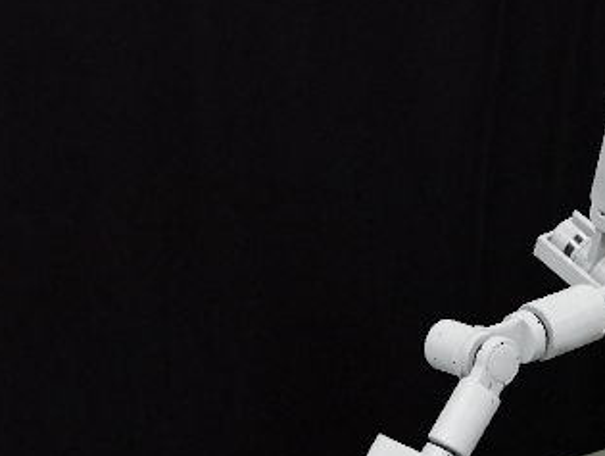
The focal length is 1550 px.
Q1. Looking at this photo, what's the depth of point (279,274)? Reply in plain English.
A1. Point (279,274) is at a depth of 8.9 feet.

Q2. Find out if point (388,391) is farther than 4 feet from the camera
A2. yes

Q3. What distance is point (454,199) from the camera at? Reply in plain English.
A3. Point (454,199) lies at roughly 9.2 feet from the camera.

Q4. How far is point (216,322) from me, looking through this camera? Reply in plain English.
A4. Point (216,322) is at a depth of 8.8 feet.

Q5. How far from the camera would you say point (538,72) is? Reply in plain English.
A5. The depth at point (538,72) is 9.1 feet.

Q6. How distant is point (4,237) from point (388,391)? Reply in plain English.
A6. The actual distance between point (388,391) and point (4,237) is close to 2.6 feet.

